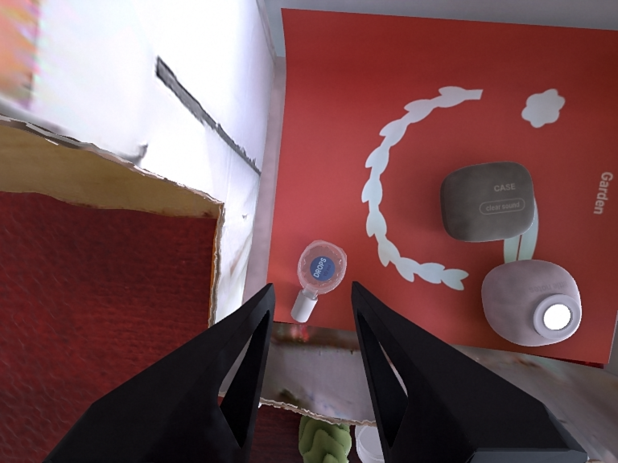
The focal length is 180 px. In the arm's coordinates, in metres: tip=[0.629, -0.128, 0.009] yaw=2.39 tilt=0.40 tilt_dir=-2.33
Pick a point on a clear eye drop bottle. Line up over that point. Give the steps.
Clear eye drop bottle: pixel (331, 264)
Where the gripper would land: (312, 283)
Error right in the picture ≈ 0.012 m
Error up in the picture ≈ 0.013 m
Picture right, in the arm's axes = (cos(yaw), sin(yaw)) = (cos(2.39), sin(2.39)) = (-0.731, 0.683)
Picture up, in the arm's axes = (-sin(yaw), cos(yaw)) = (-0.683, -0.731)
Move = error right × picture right + error up × picture up = 0.012 × (-0.731, 0.683) + 0.013 × (-0.683, -0.731) = (-0.018, -0.001) m
New position = tip + move = (0.629, -0.128) + (-0.018, -0.001) = (0.611, -0.129) m
Length of the move = √((-0.018)² + (-0.001)²) = 0.018 m
Lined up already (within 0.02 m)? 0.018 < 0.02, so yes
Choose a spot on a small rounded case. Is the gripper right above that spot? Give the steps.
Small rounded case: pixel (484, 201)
Where the gripper would land: (312, 283)
Error right in the picture ≈ 0.104 m
Error up in the picture ≈ 0.050 m
Picture right, in the arm's axes = (cos(yaw), sin(yaw)) = (cos(2.39), sin(2.39)) = (-0.731, 0.683)
Picture up, in the arm's axes = (-sin(yaw), cos(yaw)) = (-0.683, -0.731)
Move = error right × picture right + error up × picture up = 0.104 × (-0.731, 0.683) + 0.050 × (-0.683, -0.731) = (-0.110, 0.034) m
New position = tip + move = (0.629, -0.128) + (-0.110, 0.034) = (0.519, -0.094) m
Length of the move = √((-0.110)² + 0.034²) = 0.115 m
Lined up (within 0.02 m)? 0.115 ≥ 0.02, so no
